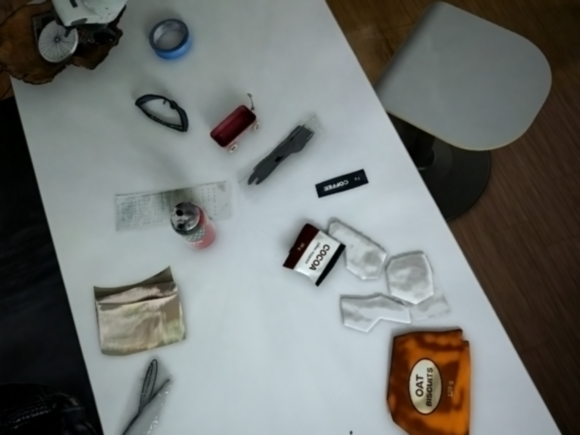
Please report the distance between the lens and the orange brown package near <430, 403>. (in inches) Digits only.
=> 38.2
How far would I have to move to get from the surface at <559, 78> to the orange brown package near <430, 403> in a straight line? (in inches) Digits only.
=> 58.4
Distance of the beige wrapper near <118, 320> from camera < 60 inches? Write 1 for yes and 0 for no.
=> 1
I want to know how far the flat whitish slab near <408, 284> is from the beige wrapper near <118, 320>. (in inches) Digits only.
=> 22.4
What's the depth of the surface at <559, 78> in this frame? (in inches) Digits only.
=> 77.6
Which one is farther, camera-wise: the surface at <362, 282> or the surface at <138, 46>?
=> surface at <138, 46>
